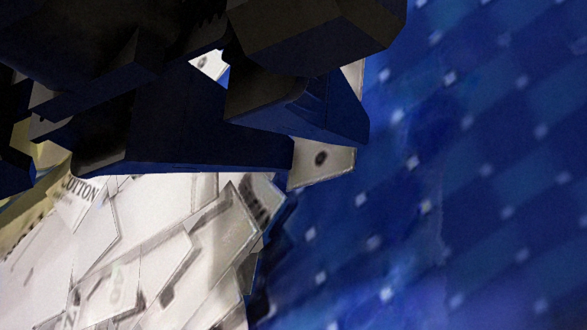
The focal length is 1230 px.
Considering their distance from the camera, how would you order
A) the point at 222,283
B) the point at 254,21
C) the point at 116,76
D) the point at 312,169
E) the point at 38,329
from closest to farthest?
1. the point at 254,21
2. the point at 116,76
3. the point at 312,169
4. the point at 222,283
5. the point at 38,329

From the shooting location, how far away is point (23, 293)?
544 millimetres

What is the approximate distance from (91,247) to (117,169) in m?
0.125

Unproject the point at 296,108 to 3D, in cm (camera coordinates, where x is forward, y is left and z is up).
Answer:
(36.3, -0.1, 1.7)

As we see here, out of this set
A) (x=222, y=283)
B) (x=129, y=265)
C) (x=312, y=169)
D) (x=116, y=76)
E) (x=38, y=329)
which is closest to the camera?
(x=116, y=76)

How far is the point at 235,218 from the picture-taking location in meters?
0.466

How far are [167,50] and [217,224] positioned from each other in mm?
126

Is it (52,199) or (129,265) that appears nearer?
(129,265)

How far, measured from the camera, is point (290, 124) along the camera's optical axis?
372 millimetres

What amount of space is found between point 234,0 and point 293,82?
0.107ft

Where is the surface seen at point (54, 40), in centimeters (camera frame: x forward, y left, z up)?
(33.6, 6.5, 3.4)

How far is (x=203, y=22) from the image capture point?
0.353m

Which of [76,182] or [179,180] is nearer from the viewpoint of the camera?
[179,180]

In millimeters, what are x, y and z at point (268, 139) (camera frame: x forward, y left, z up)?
(430, 9, 9)

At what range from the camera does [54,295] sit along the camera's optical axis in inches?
20.61

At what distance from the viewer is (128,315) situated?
488 mm

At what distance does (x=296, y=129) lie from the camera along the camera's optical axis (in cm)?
38.0

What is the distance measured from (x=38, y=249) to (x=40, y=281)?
2.0 centimetres

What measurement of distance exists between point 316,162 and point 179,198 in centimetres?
7.8

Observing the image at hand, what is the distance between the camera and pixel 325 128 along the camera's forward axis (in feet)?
1.265

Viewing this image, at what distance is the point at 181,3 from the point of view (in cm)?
35.2

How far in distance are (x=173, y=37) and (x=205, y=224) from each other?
141mm

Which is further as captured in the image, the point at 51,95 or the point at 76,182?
the point at 76,182
